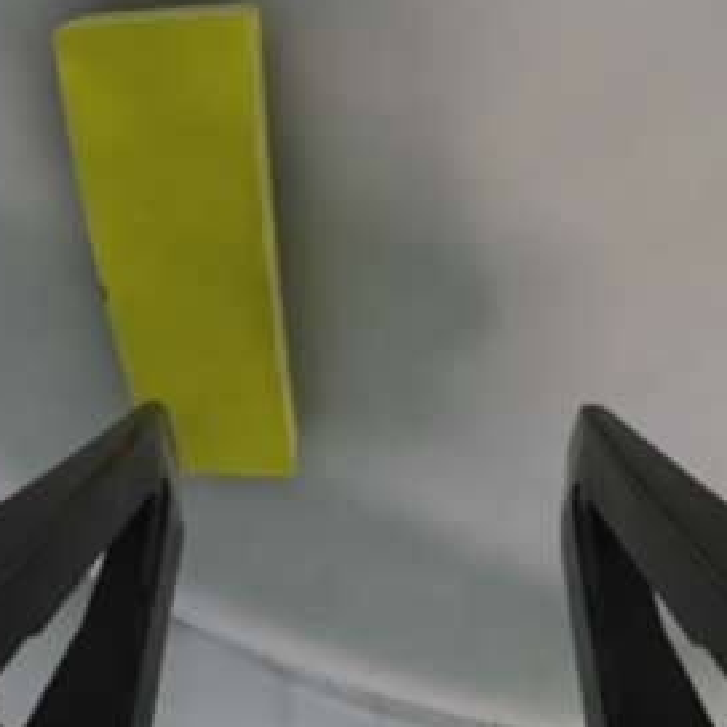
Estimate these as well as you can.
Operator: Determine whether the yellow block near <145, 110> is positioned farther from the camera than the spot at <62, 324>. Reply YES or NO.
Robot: NO
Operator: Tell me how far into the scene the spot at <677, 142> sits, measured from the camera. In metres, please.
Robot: It's roughly 0.108 metres from the lens.
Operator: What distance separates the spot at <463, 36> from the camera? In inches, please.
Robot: 3.8 inches, roughly.
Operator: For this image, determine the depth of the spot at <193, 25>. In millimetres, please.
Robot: About 84 millimetres.
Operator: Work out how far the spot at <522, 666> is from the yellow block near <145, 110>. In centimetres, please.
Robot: That's roughly 24.1 centimetres.
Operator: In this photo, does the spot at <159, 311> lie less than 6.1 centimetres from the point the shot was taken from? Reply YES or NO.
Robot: NO
